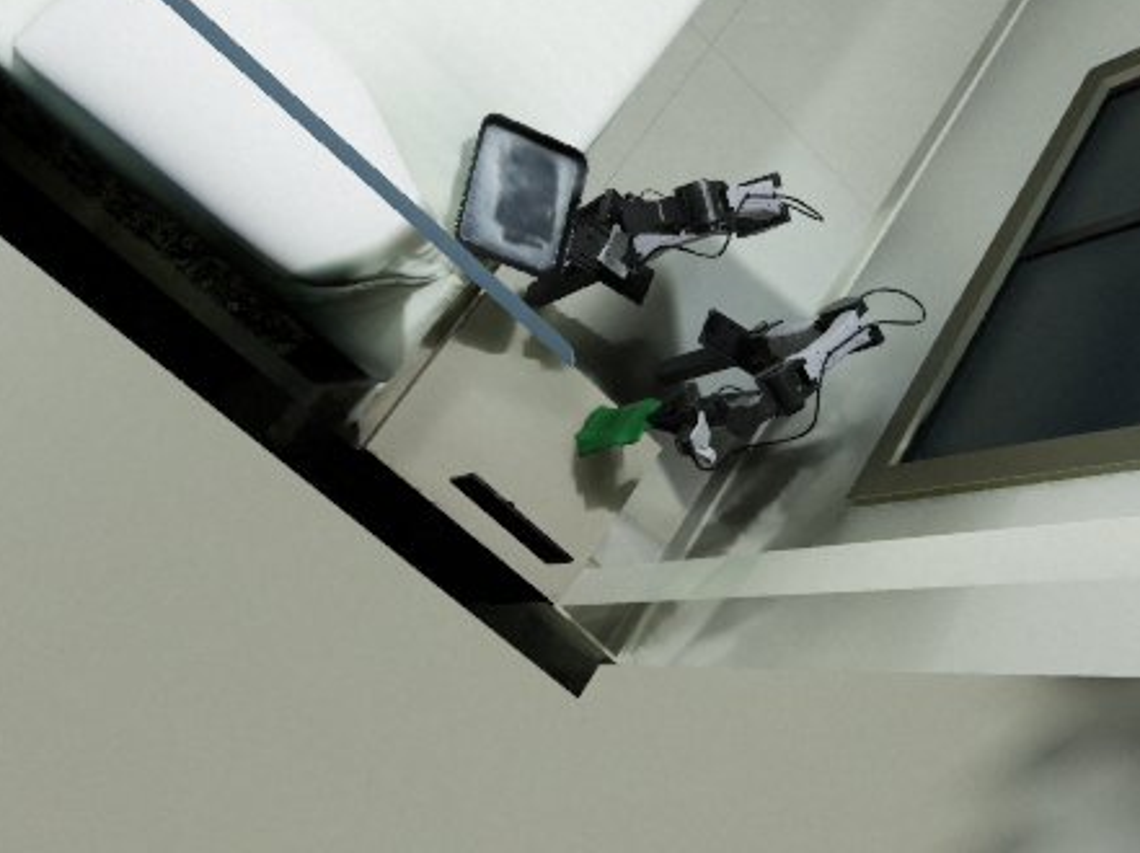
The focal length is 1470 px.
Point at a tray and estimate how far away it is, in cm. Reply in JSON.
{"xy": [533, 169], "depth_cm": 254.0}
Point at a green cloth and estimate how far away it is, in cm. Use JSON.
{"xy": [595, 432], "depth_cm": 273.7}
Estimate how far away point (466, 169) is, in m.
2.538
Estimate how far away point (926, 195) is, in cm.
361.1
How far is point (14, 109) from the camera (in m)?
2.382
